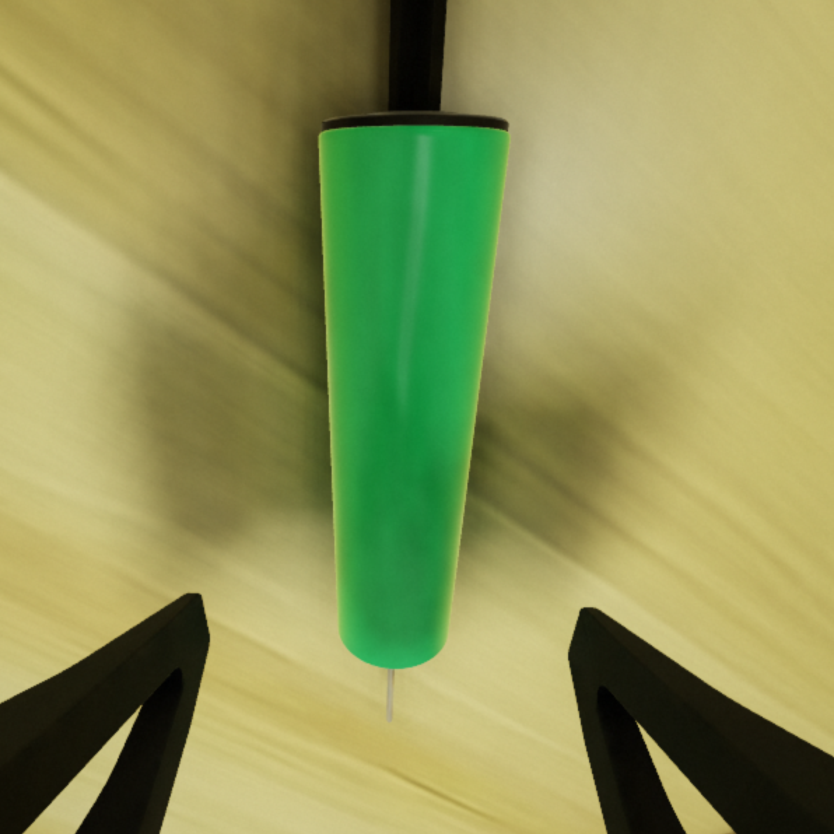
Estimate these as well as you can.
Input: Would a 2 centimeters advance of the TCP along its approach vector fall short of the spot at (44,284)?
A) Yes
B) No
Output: A)
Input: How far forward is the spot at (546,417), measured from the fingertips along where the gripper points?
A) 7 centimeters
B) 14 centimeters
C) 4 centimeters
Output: C)
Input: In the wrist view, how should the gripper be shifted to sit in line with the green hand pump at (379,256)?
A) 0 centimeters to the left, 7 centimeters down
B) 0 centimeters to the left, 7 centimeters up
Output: B)
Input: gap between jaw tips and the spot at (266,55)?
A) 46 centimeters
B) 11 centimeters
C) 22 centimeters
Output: B)
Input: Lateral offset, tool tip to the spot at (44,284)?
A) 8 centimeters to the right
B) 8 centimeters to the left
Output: B)
